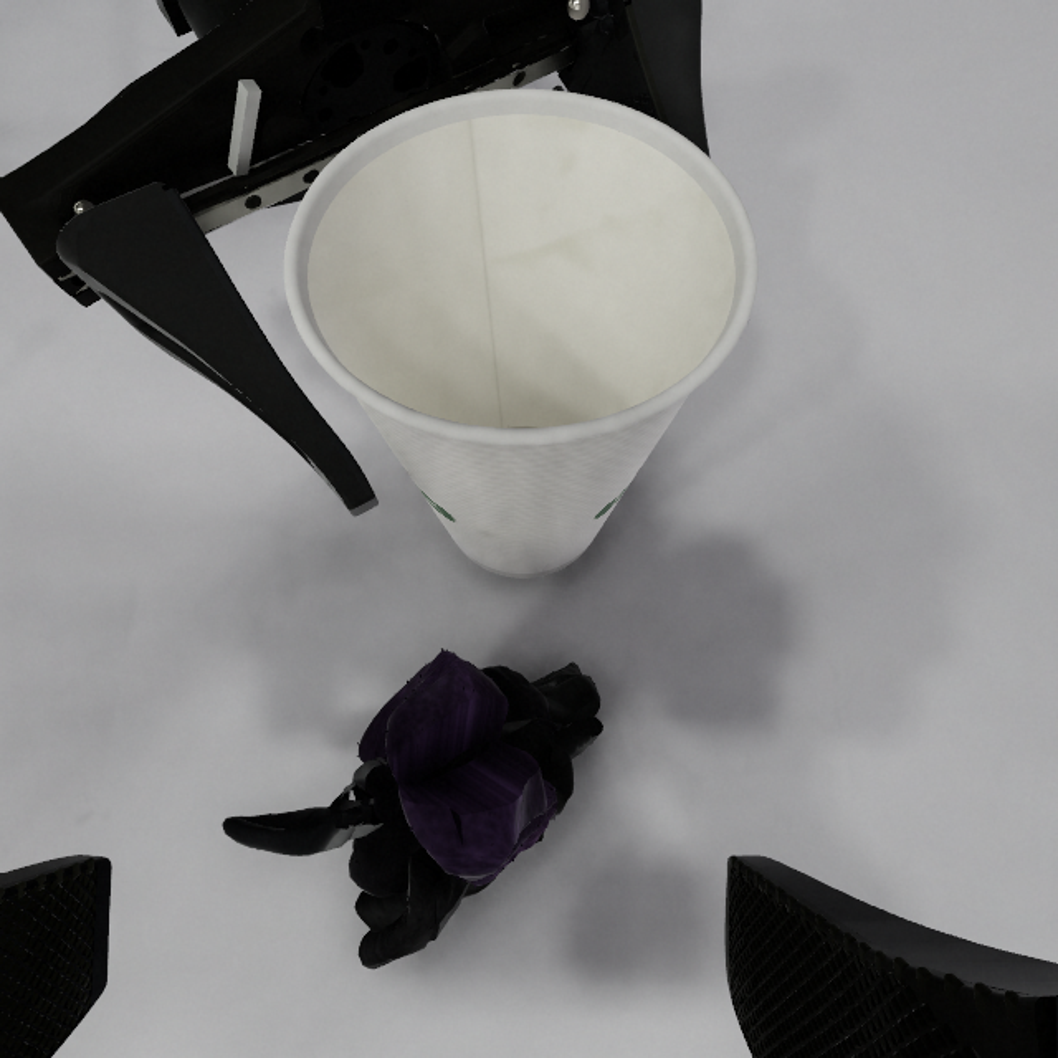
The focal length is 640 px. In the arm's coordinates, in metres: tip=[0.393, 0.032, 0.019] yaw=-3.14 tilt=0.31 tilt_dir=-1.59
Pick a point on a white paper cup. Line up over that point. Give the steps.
White paper cup: at (478, 344)
Going straight down, the gripper lands at: (450, 884)
Error right in the image ≈ 0.002 m
Error up in the image ≈ 0.144 m
Image right, in the arm's axes = (cos(yaw), sin(yaw)) = (cos(-3.14), sin(-3.14)) = (-1.000, -0.002)
Image up, in the arm's axes = (-sin(yaw), cos(yaw)) = (0.002, -1.000)
Move = error right * image right + error up * image up = 0.002 * (-1.000, -0.002) + 0.144 * (0.002, -1.000) = (-0.002, -0.144) m
Goal = tip + move = (0.393, 0.032) + (-0.002, -0.144) = (0.391, -0.112) m
Length of the move = sqrt((-0.002)^2 + (-0.144)^2) = 0.144 m
Lined up already (within 0.02 m)? 0.144 >= 0.02, so no
